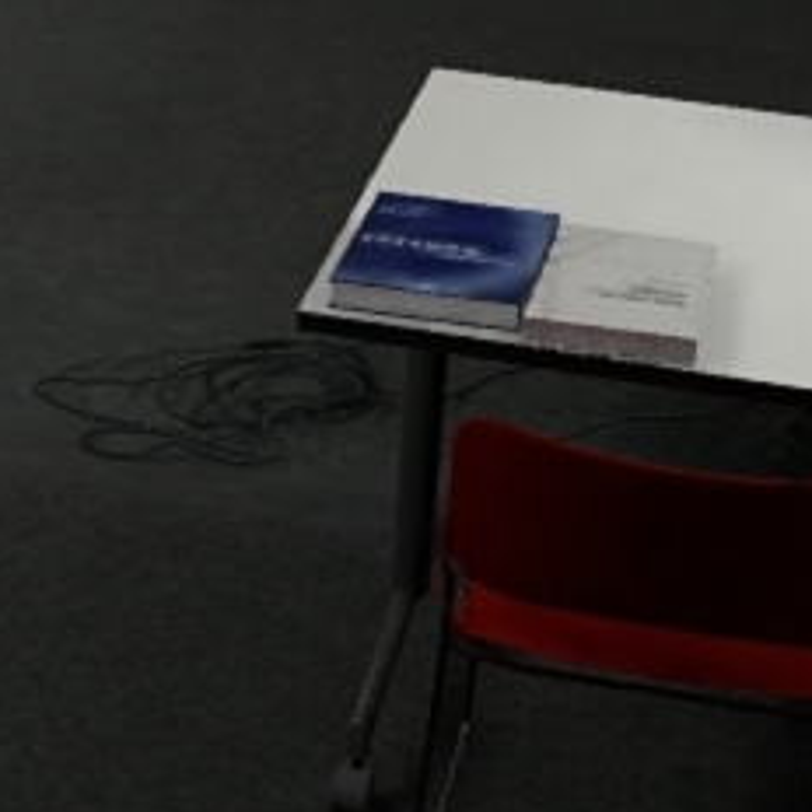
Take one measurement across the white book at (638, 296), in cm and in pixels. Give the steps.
Real size ~ 18.1 cm
Endpoints: (539, 283), (706, 306)
Size in pixels = sqrt((706 - 539)**2 + (306 - 283)**2) = 169 px
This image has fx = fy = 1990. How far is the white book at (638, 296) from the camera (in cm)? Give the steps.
Depth = focal length * real size / size in pixels = 1990 * 18.1 / 169 = 213.1 cm
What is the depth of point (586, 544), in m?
2.00
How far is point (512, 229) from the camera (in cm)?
226.1
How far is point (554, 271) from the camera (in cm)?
218.3
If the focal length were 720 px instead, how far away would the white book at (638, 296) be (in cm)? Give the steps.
Depth = focal length * real size / size in pixels = 720 * 18.1 / 169 = 77.1 cm
